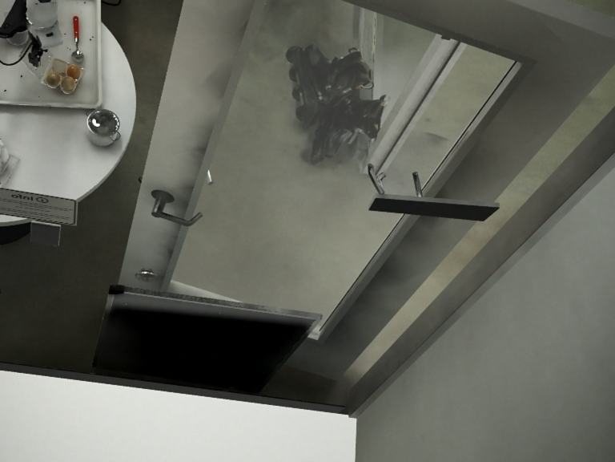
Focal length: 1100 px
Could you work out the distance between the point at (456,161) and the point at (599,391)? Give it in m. Going straight from the point at (456,161) to the point at (599,391) covers 0.68 m.
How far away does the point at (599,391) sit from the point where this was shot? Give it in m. The point at (599,391) is at a depth of 2.24 m.
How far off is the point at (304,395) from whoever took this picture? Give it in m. In camera coordinates, the point at (304,395) has a depth of 4.02 m.
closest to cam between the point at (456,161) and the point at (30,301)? The nearer to the camera, of the point at (456,161) and the point at (30,301), is the point at (456,161).
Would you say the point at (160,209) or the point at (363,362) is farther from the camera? Of the pair the point at (160,209) and the point at (363,362), the one farther out is the point at (363,362).
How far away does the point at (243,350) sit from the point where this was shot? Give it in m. The point at (243,350) sits 3.54 m from the camera.
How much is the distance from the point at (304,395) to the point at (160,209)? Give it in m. Taking depth into account, the point at (304,395) and the point at (160,209) are 1.21 m apart.
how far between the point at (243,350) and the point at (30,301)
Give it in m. A straight line from the point at (243,350) to the point at (30,301) would be 0.88 m long.
